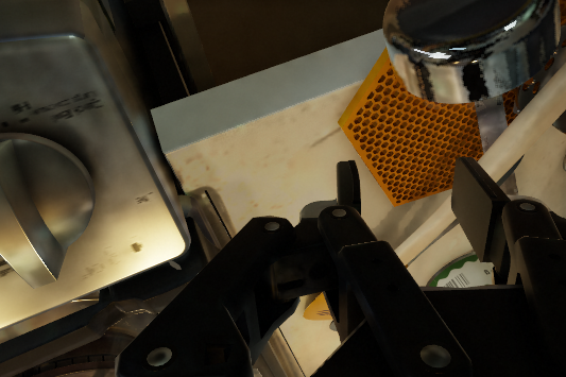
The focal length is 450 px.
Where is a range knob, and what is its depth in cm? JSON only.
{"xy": [21, 206], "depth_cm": 15.7}
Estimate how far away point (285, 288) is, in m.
0.122
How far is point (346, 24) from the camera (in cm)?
42.8
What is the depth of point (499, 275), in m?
0.132
